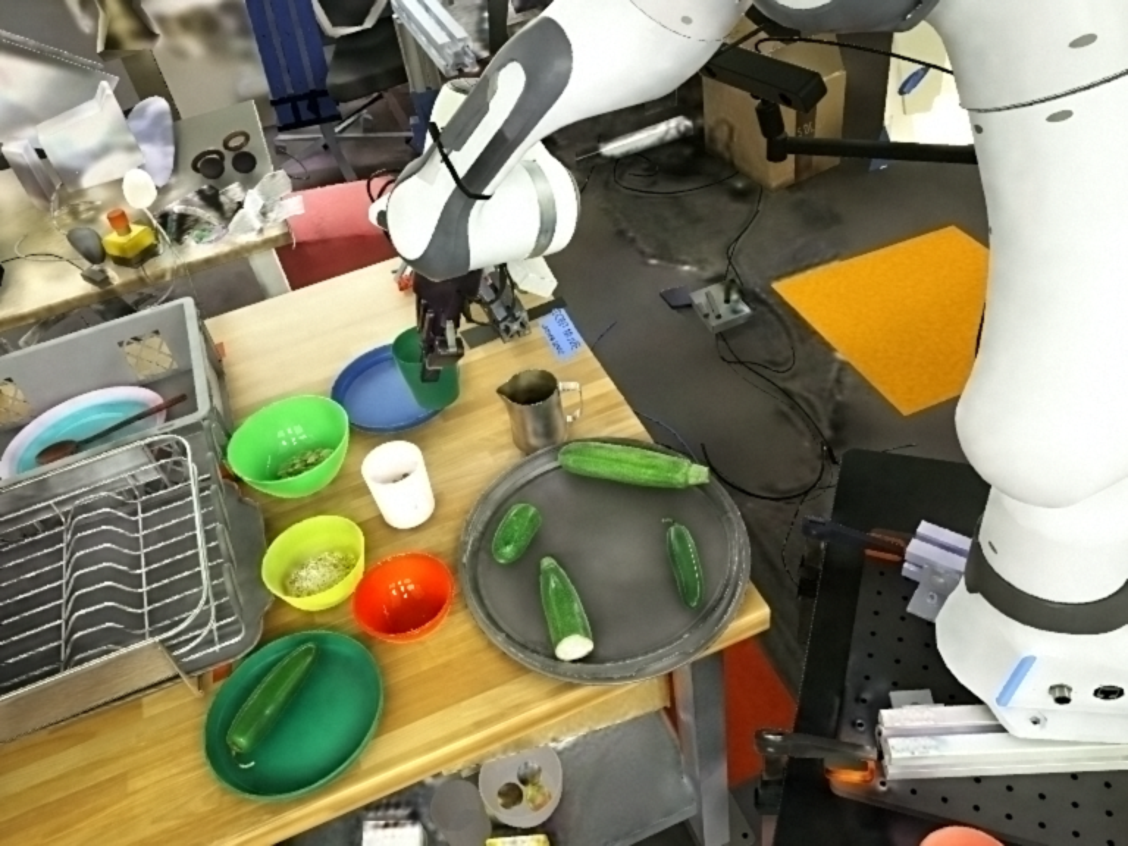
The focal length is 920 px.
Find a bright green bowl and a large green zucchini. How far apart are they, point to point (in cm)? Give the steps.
Bright green bowl: at (303, 414), depth: about 124.5 cm
Large green zucchini: at (646, 473), depth: about 109.1 cm
Offset across the image: about 45.6 cm
Depth offset = 124.5 - 109.1 = 15.4 cm
Distance = sqrt(offset across the image^2 + depth offset^2) = sqrt(45.6^2 + 15.4^2) = 48.1 cm
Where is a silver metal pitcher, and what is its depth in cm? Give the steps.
Pixel: (522, 394)
Edges: (531, 370), (557, 443)
Apparent size = sqrt((557 - 531)^2 + (443 - 370)^2) = 77 px
Physical size: about 10.0 cm
Distance from the camera = focal length * physical size / apparent size = 920 * 10.0 / 77 = 119.5 cm
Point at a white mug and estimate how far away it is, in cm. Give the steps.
Pixel: (401, 507)
Edges: (382, 445), (421, 522)
Apparent size = sqrt((421 - 382)^2 + (522 - 445)^2) = 86 px
Physical size: about 10.6 cm
Distance from the camera = focal length * physical size / apparent size = 920 * 10.6 / 86 = 113.4 cm
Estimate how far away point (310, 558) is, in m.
1.107
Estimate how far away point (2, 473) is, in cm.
125.7
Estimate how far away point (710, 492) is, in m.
1.093
